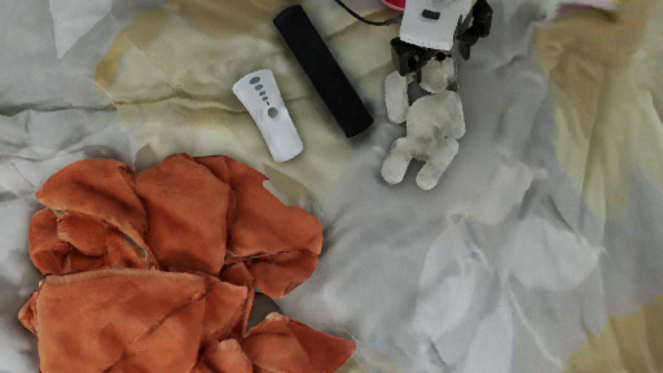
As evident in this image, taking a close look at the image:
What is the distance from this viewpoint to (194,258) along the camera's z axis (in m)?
1.079

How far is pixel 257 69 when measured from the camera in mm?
1145

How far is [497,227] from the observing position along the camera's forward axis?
113.9 centimetres

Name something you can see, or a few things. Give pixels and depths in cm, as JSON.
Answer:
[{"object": "black bar", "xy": [297, 27], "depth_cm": 114.3}, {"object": "white teddy bear", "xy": [429, 110], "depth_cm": 111.2}, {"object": "orange towel", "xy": [170, 308], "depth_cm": 102.4}, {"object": "white remote", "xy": [262, 110], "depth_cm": 110.5}]

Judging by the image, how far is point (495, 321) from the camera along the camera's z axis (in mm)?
1131

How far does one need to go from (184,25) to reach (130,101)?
13.7 centimetres

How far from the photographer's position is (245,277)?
1079 millimetres

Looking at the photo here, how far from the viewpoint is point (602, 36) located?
1.201 metres

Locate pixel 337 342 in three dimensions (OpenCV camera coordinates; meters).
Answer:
(0.008, 0.220, 1.099)

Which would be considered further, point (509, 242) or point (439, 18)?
point (509, 242)

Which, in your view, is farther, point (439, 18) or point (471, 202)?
point (471, 202)

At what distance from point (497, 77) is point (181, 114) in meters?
0.471

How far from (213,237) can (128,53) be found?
293 millimetres

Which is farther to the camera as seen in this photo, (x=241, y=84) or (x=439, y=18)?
(x=241, y=84)

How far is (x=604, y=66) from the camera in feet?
3.924

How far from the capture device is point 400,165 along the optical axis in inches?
44.65

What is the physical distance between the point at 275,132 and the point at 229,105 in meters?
0.079

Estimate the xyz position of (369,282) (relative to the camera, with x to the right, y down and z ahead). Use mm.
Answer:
(56, 141, 1140)
